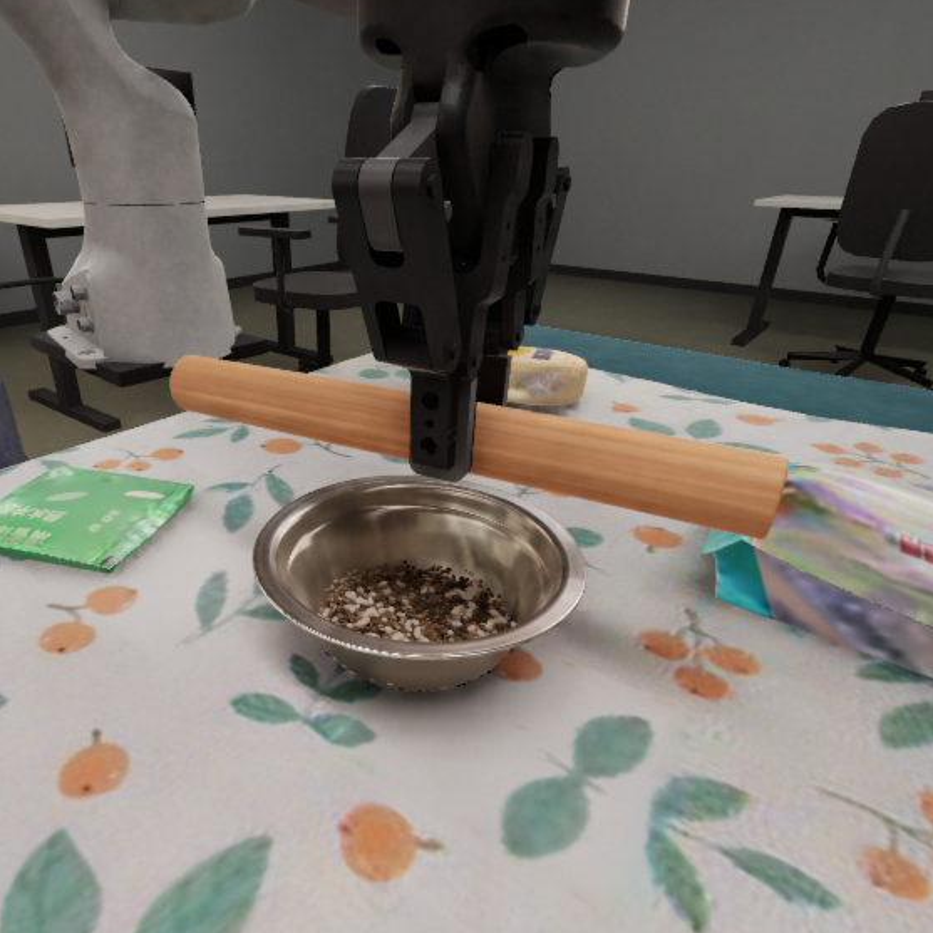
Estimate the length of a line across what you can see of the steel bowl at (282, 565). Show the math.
Real size ≈ 12.3 cm
Edge pixels: (258, 583), (586, 583)
Size in pixels = 586 - 258 = 328 px
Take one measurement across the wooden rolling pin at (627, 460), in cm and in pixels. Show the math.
Real size ≈ 2.6 cm
Edge pixels: (620, 507), (633, 428)
Size in pixels = √((633 - 620)² + (507 - 428)²) = 80 px
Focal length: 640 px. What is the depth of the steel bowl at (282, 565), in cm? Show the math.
Depth = focal length · real size / size in pixels = 640 · 12.3 / 328 = 24.0 cm
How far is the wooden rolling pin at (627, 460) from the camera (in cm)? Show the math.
Depth = focal length · real size / size in pixels = 640 · 2.6 / 80 = 20.8 cm
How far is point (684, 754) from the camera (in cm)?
22.7
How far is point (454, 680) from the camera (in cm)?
24.2
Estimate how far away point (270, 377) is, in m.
0.27
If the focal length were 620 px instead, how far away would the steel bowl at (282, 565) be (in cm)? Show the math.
Depth = focal length · real size / size in pixels = 620 · 12.3 / 328 = 23.2 cm
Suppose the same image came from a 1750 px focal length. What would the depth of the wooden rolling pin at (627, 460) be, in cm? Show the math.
Depth = focal length · real size / size in pixels = 1750 · 2.6 / 80 = 56.9 cm
